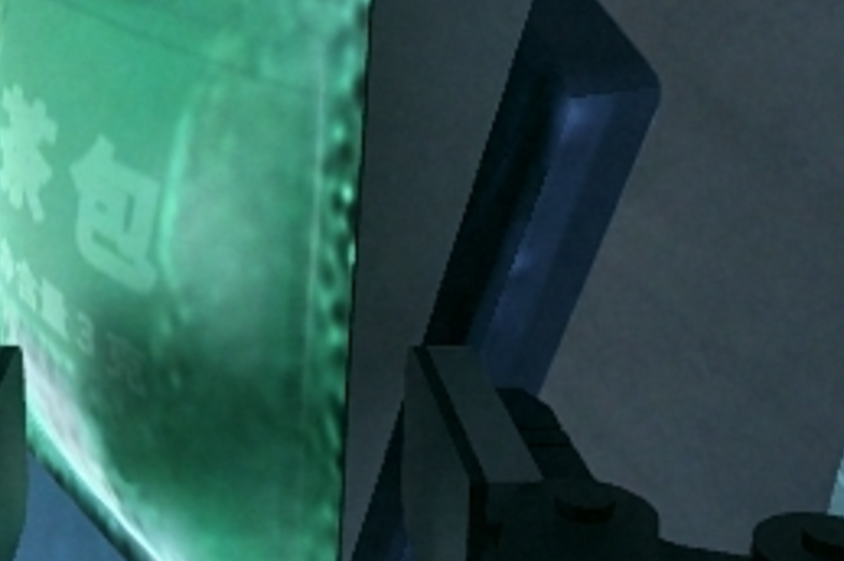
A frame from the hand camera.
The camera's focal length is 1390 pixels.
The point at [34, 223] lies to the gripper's left.
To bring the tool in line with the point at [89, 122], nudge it left.
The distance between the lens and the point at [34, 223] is 17 centimeters.
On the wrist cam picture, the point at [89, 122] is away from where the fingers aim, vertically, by 3 centimeters up.
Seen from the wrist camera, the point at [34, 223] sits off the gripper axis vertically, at 2 centimeters up.
